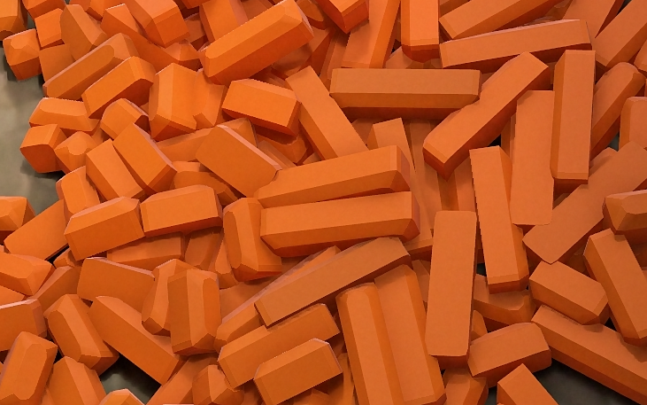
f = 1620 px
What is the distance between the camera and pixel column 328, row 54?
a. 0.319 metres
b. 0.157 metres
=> a
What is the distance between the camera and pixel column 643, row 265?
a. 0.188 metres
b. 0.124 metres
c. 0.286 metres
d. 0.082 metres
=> c
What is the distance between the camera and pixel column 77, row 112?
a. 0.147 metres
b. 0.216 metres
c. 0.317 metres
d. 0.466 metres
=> c
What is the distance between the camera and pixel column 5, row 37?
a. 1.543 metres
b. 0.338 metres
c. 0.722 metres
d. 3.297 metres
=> b
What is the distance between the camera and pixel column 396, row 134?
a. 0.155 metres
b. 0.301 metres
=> b
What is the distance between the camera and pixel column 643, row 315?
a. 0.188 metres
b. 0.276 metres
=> b
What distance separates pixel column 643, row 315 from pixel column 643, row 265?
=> 0.014 metres
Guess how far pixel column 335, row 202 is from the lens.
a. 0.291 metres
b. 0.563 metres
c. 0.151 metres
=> a
